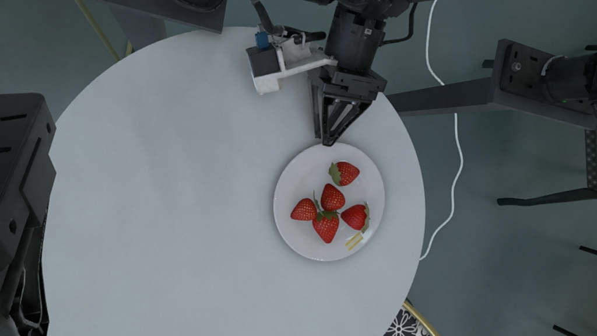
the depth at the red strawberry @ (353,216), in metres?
It's about 0.46 metres away.
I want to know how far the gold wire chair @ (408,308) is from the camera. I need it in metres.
Approximately 0.73 metres.
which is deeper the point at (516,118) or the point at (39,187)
The point at (516,118), by depth.
